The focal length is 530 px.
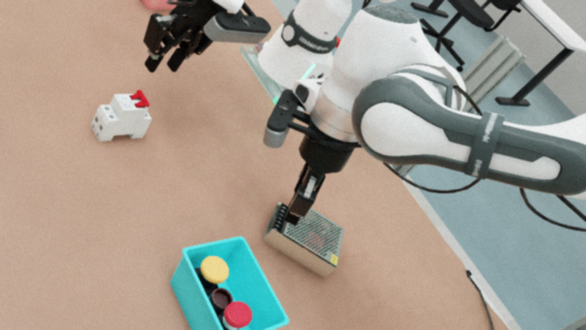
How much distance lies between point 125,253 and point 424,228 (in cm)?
71.6

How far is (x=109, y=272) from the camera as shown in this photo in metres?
0.719

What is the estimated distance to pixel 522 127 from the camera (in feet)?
1.796

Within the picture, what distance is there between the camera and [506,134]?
53.9 cm

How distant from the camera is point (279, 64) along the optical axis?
1.233m

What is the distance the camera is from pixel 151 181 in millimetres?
867

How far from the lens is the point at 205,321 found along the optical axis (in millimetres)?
693

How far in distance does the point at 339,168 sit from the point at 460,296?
0.524 meters

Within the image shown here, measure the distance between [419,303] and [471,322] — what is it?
139mm

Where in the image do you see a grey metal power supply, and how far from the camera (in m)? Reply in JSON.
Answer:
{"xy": [292, 242], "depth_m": 0.902}

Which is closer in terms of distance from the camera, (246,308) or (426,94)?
(426,94)

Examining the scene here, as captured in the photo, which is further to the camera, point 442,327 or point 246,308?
point 442,327

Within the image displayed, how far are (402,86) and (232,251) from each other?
1.229 ft

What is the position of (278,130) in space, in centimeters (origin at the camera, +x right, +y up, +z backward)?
(-1.9, 4.7, -71.8)

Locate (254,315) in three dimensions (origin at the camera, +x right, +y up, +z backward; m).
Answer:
(-0.056, -0.217, -0.770)

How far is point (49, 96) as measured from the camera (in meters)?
0.869

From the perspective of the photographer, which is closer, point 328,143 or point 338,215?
point 328,143

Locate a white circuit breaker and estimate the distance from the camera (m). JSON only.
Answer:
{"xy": [133, 121], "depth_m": 0.868}

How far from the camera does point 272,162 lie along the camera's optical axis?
3.529 feet
